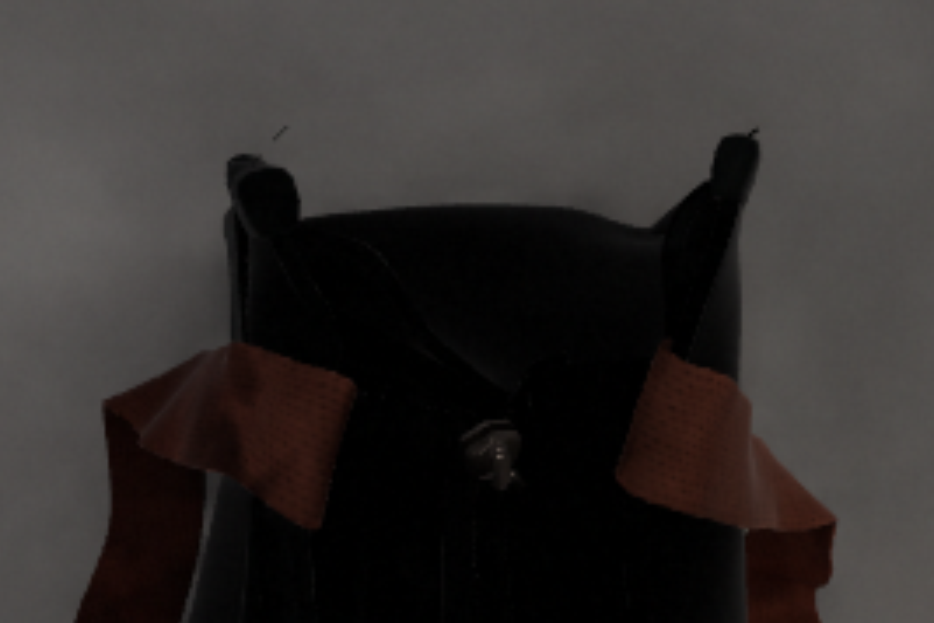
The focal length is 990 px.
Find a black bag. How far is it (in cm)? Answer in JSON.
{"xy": [501, 544], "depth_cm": 17.8}
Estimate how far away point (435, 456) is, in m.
0.18
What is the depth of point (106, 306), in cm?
36.7
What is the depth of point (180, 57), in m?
0.38
